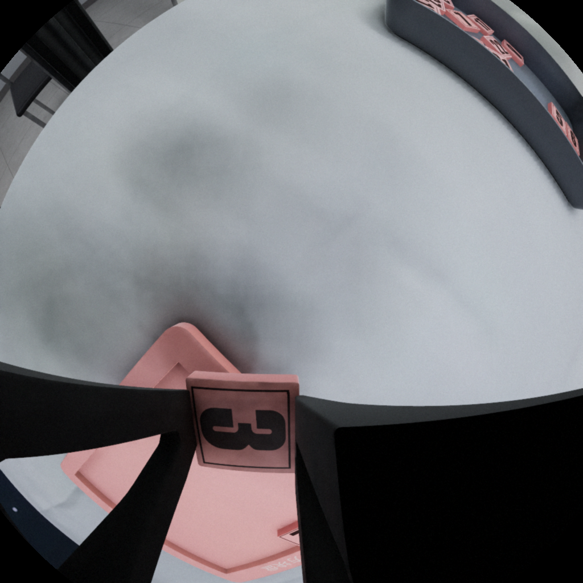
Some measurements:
Which has the larger distance to the camera, the pink number tile seen at (262, 431) or the spot at pixel (369, 158)? Return JSON.
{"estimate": "spot at pixel (369, 158)"}

Which is farther away in this picture, the spot at pixel (153, 504) or the spot at pixel (421, 171)? Return JSON.
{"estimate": "spot at pixel (421, 171)"}

Give the depth of the spot at pixel (126, 168) relative to the camera. Answer in inches. Return JSON.
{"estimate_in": 4.0}

How far does the pink number tile seen at (262, 431) sit from the spot at pixel (94, 138), in inches? Return JSON.
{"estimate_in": 7.0}

Can you tell how far the spot at pixel (55, 366) is from the camera, in inches? Return JSON.
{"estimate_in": 4.2}

How far from the spot at pixel (126, 168) is the spot at pixel (369, 158), in inches? Return JSON.
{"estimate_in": 5.0}

How much is the distance from the spot at pixel (421, 171) to the spot at pixel (255, 194), in inches? Return JSON.
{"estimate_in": 3.5}

Quick check: how far is the spot at pixel (153, 504) from the spot at pixel (55, 366), in inches? Return JSON.
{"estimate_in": 5.7}

